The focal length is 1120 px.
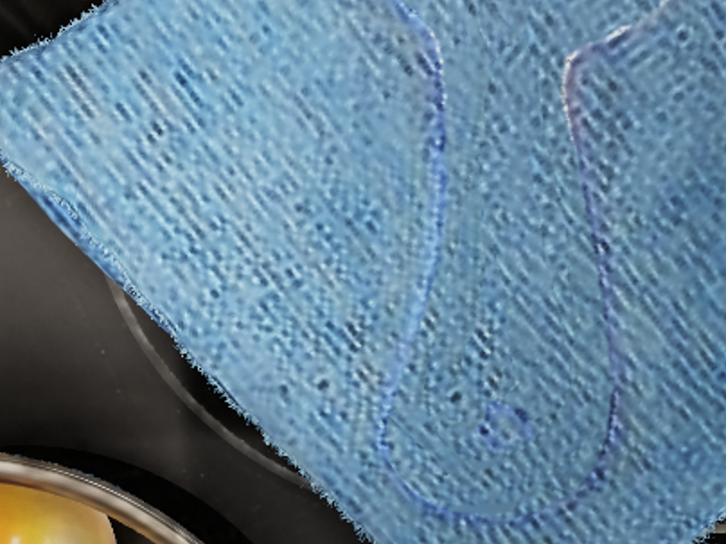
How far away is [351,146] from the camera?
0.15 metres

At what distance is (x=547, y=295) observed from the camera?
153 millimetres

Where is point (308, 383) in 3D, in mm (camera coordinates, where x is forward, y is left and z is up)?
(155, 8, -16)

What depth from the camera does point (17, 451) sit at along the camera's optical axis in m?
0.15

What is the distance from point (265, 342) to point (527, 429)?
0.04m

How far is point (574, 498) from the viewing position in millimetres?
154

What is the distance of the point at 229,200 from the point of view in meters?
0.15

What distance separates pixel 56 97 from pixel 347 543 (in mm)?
76

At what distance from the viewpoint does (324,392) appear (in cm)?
15.5

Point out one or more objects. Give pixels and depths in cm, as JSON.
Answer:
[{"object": "blue cloth", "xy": [575, 76], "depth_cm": 15.1}]

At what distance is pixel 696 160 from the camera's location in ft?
0.49

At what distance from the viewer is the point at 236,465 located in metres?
0.16

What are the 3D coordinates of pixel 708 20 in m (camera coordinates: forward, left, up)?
(0.149, -0.046, 0.033)

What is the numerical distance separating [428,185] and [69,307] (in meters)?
0.06

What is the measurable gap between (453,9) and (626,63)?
2.4 cm
